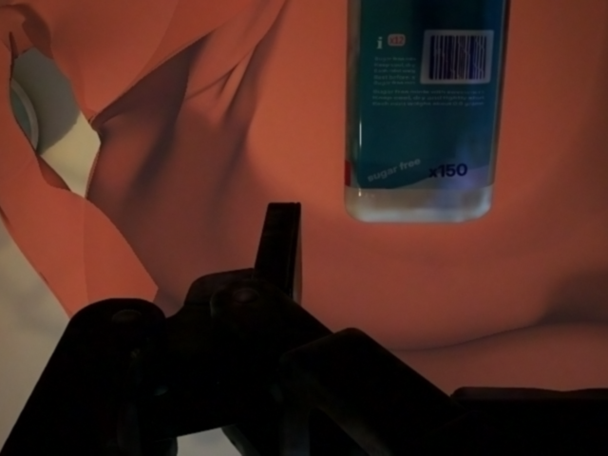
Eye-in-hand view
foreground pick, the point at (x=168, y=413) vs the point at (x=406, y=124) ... point at (x=168, y=413)
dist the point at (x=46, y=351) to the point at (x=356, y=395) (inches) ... 11.9
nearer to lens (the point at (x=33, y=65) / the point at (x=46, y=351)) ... point at (x=33, y=65)
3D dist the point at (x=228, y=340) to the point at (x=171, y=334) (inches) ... 0.4
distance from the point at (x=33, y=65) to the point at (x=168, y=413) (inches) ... 9.3
